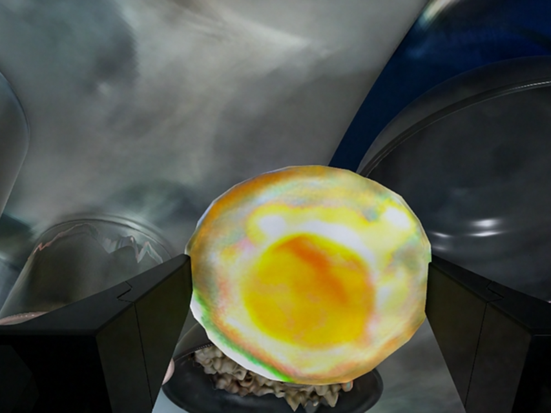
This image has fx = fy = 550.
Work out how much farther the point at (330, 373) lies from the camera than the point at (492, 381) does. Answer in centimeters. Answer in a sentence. The additional distance from the camera to the point at (330, 373), beyond the point at (492, 381), is 5.8 cm.
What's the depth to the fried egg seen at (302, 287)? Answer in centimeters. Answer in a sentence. The camera is separated from the fried egg seen at (302, 287) by 18.0 cm.
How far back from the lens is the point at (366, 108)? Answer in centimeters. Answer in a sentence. In camera coordinates, the point at (366, 108) has a depth of 33.2 cm.
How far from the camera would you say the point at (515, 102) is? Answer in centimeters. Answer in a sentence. The estimated depth of the point at (515, 102) from the camera is 31.5 cm.
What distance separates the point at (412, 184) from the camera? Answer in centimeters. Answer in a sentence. The z-distance from the camera to the point at (412, 184) is 36.3 cm.
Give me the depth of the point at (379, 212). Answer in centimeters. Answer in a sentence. From the viewpoint of this photo, the point at (379, 212) is 16.8 cm away.
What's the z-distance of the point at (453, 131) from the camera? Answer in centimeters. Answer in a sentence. Measured from the camera, the point at (453, 131) is 33.4 cm away.
